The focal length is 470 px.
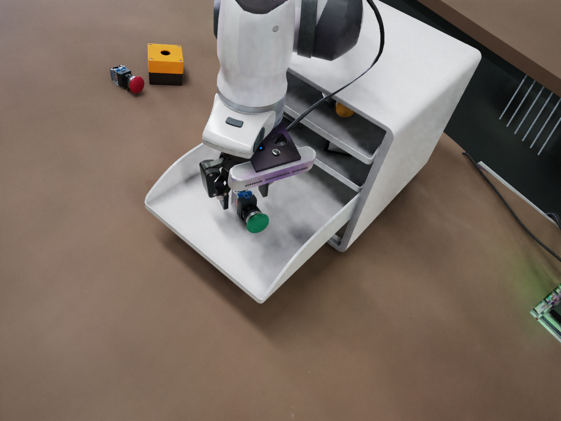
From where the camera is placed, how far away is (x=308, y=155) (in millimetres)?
605

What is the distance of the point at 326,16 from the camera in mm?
554

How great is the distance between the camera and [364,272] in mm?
850

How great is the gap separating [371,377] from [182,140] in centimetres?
59.7

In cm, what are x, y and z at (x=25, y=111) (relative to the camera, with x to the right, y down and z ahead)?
(-52.1, -20.2, 95.3)

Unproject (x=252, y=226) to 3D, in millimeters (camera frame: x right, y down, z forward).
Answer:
(-44, 25, 722)

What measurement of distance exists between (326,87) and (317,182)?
0.694 ft

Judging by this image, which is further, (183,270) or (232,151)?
(183,270)

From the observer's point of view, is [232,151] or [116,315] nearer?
[232,151]

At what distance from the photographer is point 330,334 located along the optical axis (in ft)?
2.474

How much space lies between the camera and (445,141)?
1.167 metres

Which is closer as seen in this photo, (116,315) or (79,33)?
(116,315)

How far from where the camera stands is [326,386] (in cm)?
69.7

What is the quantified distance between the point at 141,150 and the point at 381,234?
1.680ft

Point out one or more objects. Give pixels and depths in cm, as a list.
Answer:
- red push button [118, 78]: 104.4 cm
- green push button [256, 220]: 71.7 cm

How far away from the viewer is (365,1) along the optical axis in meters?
0.912

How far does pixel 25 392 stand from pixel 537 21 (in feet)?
6.695

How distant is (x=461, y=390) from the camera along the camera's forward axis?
0.735 meters
